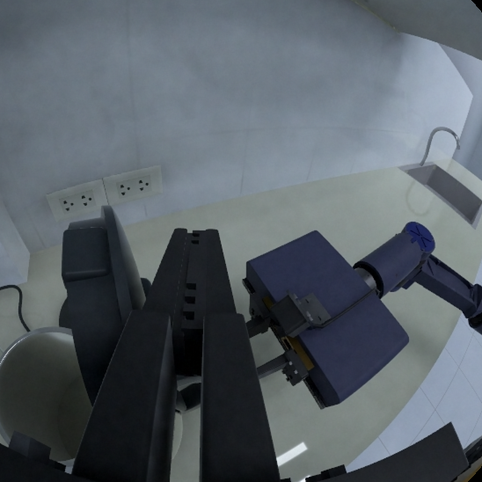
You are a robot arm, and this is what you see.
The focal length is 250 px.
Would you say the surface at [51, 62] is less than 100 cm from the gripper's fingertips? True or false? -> True
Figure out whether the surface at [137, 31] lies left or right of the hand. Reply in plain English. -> In the photo, the surface at [137, 31] is found to the left of the gripper.
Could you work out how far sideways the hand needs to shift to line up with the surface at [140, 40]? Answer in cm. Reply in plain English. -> Lining my fingers up with the surface at [140, 40] takes a sideways move of 11 cm left.
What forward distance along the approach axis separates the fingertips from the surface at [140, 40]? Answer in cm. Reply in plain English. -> In the pointing direction, the distance still to close between the jaws and the surface at [140, 40] is 35 cm.
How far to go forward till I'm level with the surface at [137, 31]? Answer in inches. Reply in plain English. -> The axial distance from the jaws to the surface at [137, 31] is 14 in.
